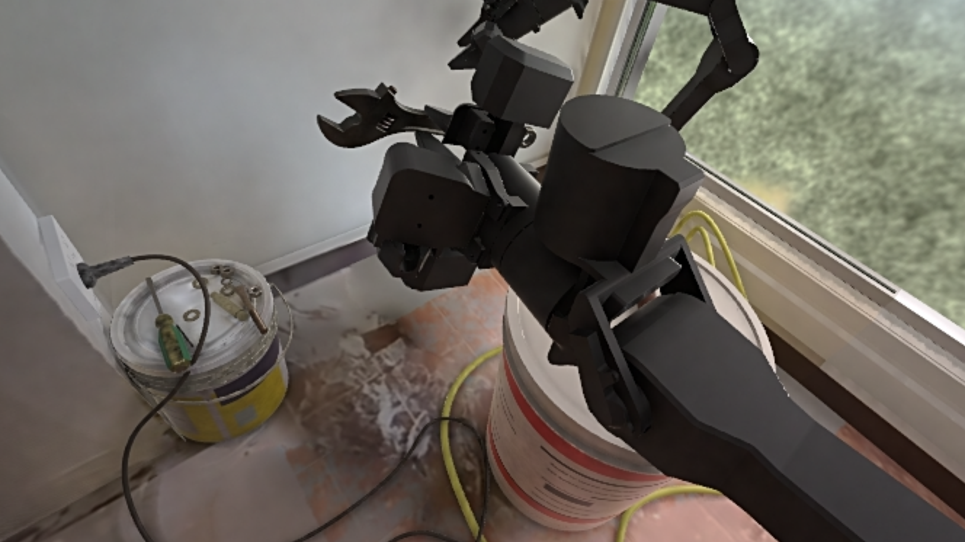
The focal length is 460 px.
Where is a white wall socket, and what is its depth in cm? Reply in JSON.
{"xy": [71, 284], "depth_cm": 47.7}
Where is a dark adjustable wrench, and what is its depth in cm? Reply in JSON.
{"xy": [380, 119], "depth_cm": 32.7}
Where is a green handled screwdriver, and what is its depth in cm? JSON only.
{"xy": [176, 358], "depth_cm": 53.6}
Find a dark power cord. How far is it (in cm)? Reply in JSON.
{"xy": [481, 525], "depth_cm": 65.9}
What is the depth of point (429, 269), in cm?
32.6
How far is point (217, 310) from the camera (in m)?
0.618
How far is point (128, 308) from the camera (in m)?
0.595
